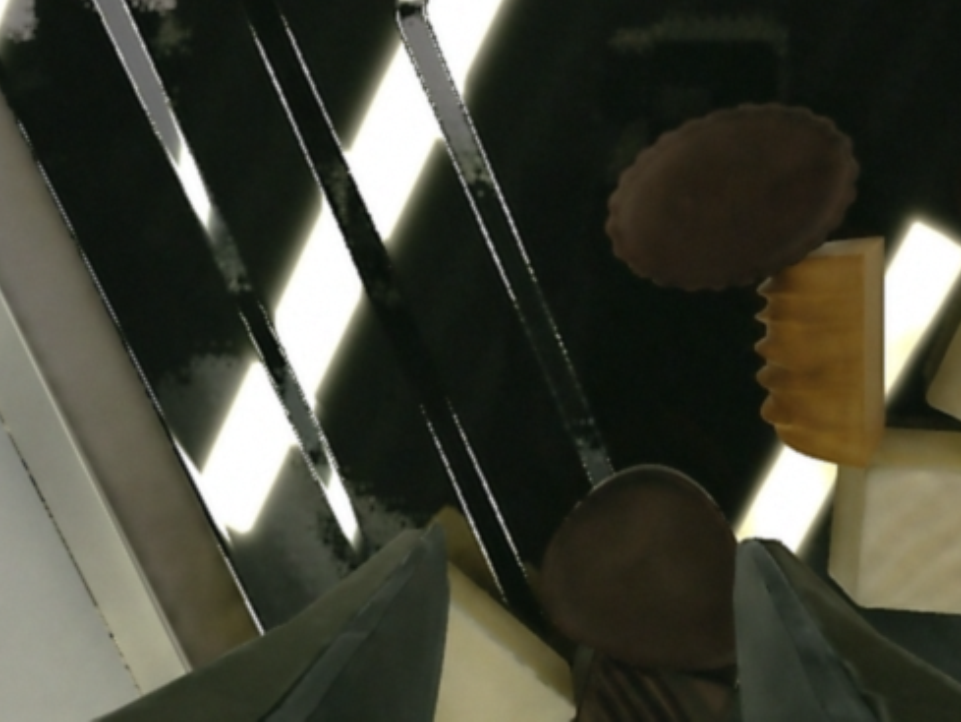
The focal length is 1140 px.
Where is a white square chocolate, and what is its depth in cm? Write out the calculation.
Location: (903, 553)
Endpoints: (917, 609), (930, 431)
Size in pixels = √((930 − 917)² + (609 − 431)²) = 178 px
Real size ≈ 2.8 cm
Distance from the camera = focal length × real size / size in pixels = 1140 × 2.8 / 178 = 17.9 cm
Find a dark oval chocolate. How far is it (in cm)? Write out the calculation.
Location: (779, 180)
Endpoints: (613, 243), (852, 151)
Size in pixels = √((852 − 613)² + (243 − 151)²) = 256 px
Real size ≈ 3.7 cm
Distance from the camera = focal length × real size / size in pixels = 1140 × 3.7 / 256 = 16.5 cm
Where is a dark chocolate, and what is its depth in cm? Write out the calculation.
Location: (653, 557)
Endpoints: (636, 664), (640, 464)
Size in pixels = √((640 − 636)² + (664 − 464)²) = 200 px
Real size ≈ 3.3 cm
Distance from the camera = focal length × real size / size in pixels = 1140 × 3.3 / 200 = 18.8 cm
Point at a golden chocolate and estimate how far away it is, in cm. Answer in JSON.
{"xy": [832, 418], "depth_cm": 16.6}
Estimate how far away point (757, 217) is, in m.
0.165
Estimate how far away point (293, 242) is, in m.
0.188
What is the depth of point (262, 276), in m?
0.190
